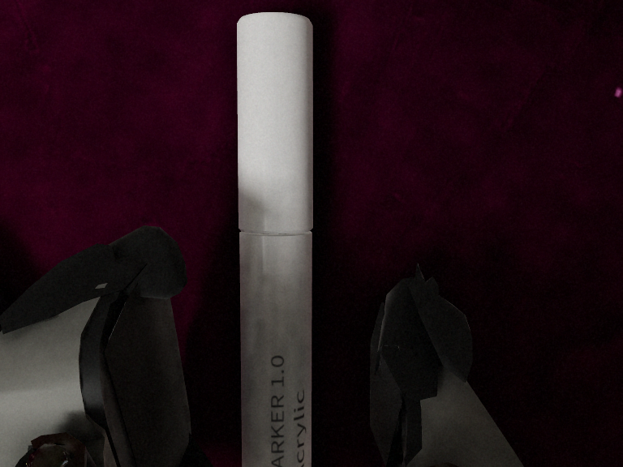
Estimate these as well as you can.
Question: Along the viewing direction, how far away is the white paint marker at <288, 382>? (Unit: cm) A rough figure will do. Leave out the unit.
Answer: 13

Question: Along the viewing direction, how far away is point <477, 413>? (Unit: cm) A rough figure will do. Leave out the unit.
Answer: 10

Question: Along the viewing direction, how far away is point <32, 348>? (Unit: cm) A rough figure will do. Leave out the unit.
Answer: 9

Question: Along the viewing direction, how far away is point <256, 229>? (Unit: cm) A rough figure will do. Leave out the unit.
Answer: 13

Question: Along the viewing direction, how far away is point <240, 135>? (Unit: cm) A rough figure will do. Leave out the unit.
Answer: 13

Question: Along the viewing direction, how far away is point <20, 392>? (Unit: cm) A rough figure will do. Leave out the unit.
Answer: 8

